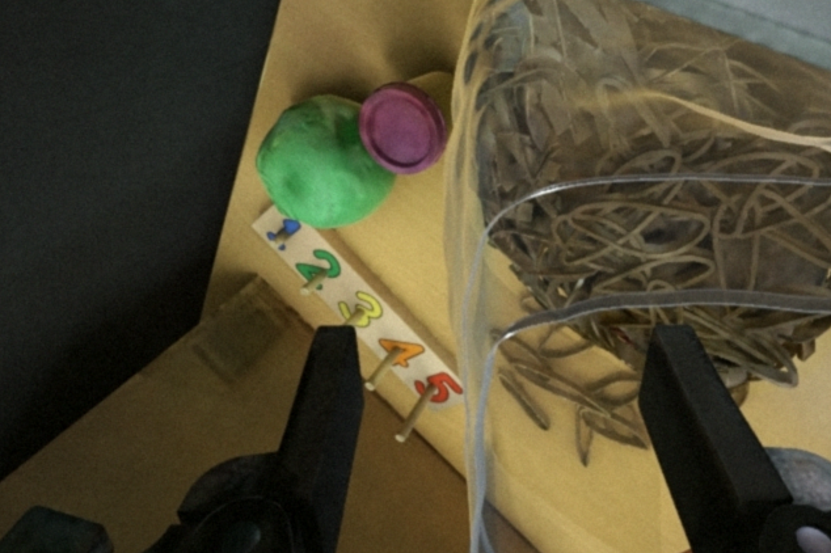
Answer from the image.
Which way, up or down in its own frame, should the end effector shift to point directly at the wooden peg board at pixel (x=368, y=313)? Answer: down
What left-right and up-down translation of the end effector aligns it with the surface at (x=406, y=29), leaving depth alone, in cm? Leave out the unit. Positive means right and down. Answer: [-4.3, -1.4]
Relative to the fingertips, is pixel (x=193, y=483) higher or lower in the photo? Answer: lower
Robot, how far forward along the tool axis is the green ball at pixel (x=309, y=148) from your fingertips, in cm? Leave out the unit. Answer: 20.1
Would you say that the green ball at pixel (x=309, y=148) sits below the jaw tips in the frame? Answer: no
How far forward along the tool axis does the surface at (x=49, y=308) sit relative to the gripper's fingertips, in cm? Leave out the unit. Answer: 23.2
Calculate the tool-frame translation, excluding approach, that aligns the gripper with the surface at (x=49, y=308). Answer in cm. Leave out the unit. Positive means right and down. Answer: [-30.7, 17.4]
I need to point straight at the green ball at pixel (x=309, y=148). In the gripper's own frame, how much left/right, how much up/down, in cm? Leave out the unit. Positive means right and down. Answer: [-9.4, 3.9]
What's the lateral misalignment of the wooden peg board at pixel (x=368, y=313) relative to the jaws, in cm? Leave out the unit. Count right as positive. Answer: -8.4
